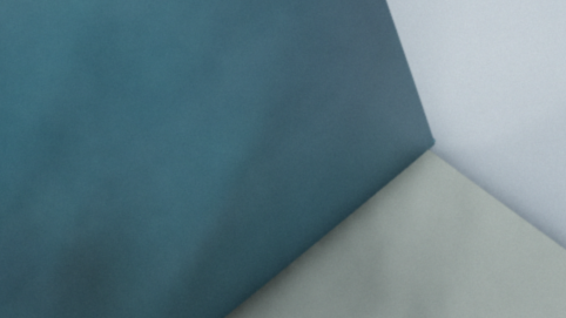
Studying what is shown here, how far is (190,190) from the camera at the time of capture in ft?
0.58

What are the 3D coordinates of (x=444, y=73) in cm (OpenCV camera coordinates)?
(6.2, -3.3, 25.6)

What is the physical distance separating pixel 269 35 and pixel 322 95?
28mm

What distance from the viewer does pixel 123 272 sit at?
175 mm

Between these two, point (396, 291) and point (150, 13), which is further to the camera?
point (396, 291)

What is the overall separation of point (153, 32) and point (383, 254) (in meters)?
0.11

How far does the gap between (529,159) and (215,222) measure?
0.12 metres

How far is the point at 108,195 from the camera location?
16.3cm

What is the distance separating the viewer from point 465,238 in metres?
0.20

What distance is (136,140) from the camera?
0.529 feet

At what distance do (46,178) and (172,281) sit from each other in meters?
0.06

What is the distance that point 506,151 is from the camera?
230 millimetres

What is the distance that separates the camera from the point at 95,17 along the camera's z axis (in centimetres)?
14.4

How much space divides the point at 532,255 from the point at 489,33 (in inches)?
4.10

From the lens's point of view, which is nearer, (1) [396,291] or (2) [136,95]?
(2) [136,95]

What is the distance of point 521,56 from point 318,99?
10.4 centimetres

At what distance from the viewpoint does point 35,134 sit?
0.15 metres

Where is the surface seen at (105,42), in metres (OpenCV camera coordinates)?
(-0.045, -0.030, 0.147)

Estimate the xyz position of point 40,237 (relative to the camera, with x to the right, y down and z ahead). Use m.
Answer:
(-0.068, 0.022, 0.156)

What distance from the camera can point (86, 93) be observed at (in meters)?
0.15
